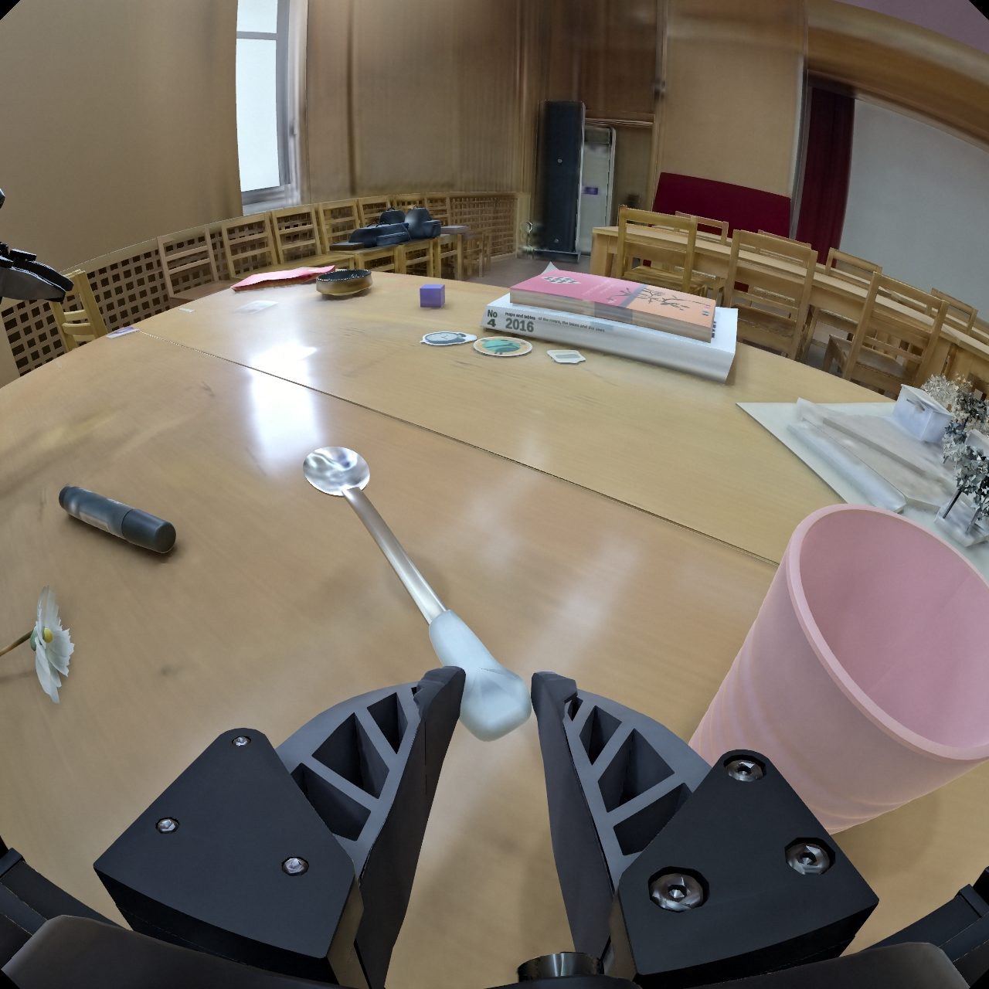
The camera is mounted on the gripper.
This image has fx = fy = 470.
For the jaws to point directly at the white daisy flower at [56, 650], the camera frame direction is down.
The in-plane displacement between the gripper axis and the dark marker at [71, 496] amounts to 29.1 cm to the left and 4.0 cm up.
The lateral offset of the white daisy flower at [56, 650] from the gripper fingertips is 22.1 cm to the left.
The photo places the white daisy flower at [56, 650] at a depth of 15.6 cm.
